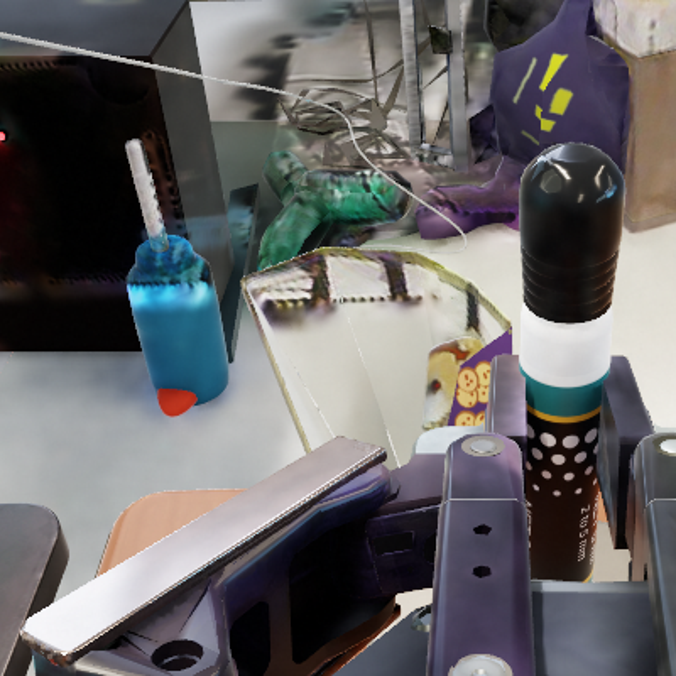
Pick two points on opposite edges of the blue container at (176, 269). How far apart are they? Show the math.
True span ~ 11.7 cm
Edges: (126, 280), (209, 263)
Apparent span = sqrt((209 - 126)**2 + (280 - 263)**2) = 85 px
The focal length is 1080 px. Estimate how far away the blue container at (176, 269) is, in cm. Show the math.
Depth = focal length * true span / apparent span = 1080 * 11.7 / 85 = 148.7 cm
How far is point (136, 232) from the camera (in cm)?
163.4
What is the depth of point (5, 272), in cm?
167.7
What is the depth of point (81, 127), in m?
1.531
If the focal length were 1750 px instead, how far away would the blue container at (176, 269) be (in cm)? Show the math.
Depth = focal length * true span / apparent span = 1750 * 11.7 / 85 = 240.9 cm
